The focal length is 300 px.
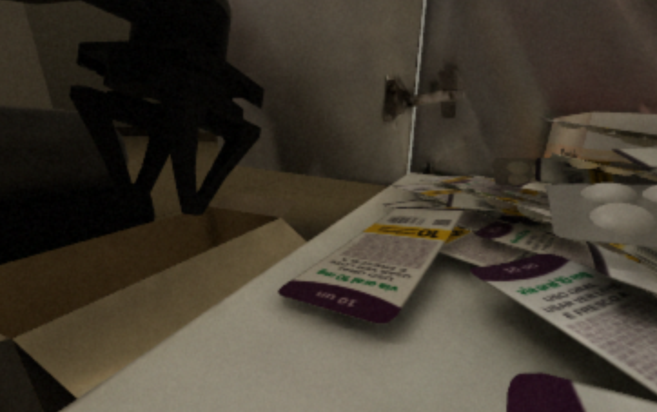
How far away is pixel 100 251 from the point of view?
1.016 feet

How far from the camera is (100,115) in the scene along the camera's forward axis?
238 millimetres

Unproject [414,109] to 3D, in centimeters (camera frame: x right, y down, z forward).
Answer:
(11.3, -11.4, 36.5)

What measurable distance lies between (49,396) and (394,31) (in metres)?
0.418

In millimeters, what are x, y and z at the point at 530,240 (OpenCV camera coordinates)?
(97, 17, 125)

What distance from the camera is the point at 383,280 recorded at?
0.097m

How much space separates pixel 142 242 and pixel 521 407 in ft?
1.215

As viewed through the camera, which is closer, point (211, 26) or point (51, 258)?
point (211, 26)

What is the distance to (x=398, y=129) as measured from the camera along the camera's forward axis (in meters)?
0.374

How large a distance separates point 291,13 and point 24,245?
0.384 meters

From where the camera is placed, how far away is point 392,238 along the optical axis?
0.430 ft

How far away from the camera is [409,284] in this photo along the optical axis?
9.3cm

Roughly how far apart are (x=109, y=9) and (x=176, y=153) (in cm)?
8.3

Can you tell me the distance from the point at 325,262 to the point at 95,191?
397mm

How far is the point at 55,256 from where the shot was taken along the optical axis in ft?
0.923

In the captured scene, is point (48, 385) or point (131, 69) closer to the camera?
point (48, 385)

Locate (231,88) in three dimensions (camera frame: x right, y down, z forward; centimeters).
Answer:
(-6.4, -8.3, 24.6)

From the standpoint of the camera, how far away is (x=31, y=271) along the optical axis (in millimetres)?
269

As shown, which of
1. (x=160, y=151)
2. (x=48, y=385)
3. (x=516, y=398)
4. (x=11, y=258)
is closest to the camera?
(x=516, y=398)

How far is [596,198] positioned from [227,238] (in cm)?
39.2

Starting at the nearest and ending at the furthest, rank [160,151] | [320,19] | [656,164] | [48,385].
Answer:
[656,164] → [48,385] → [160,151] → [320,19]

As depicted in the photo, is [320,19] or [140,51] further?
[320,19]

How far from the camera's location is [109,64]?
0.735ft
